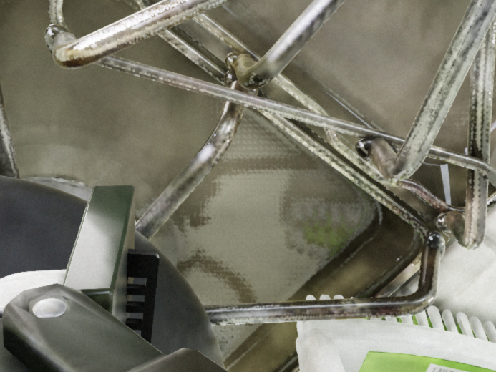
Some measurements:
Compute the lateral displacement of the spot at pixel x=401, y=1 from the center of the fingertips. Give it in millimeters.
=> 43 to the right
Approach-axis distance from fingertips to the spot at pixel x=401, y=1, please. Give it in millimeters. Digits only.
=> 149
